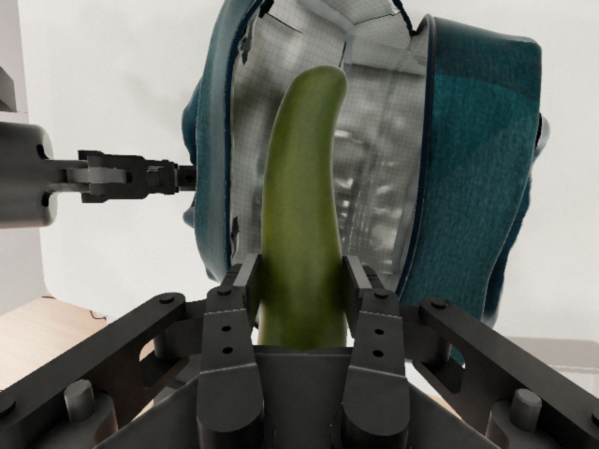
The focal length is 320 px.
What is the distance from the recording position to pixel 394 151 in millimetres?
313

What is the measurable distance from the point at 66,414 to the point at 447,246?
0.462 ft

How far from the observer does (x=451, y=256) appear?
0.14 metres

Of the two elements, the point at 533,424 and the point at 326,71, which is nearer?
the point at 533,424

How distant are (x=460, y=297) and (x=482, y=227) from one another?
0.118ft

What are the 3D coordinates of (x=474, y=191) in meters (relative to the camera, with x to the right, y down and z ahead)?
(0.076, -0.014, 0.137)

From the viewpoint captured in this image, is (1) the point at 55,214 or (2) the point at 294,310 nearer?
(2) the point at 294,310

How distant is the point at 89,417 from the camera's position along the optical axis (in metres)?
0.07

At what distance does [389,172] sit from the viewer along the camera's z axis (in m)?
0.32

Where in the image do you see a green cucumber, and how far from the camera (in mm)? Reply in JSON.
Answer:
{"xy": [287, 273], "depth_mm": 139}

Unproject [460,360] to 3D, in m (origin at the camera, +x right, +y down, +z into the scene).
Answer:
(0.086, 0.073, 0.169)

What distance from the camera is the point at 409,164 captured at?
313 millimetres

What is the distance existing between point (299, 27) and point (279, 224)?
136mm

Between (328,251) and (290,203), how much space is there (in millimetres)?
28

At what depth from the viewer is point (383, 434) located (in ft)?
0.17

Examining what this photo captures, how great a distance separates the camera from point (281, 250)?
0.469ft

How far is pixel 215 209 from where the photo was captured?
18.2 cm

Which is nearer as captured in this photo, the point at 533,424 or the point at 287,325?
the point at 533,424
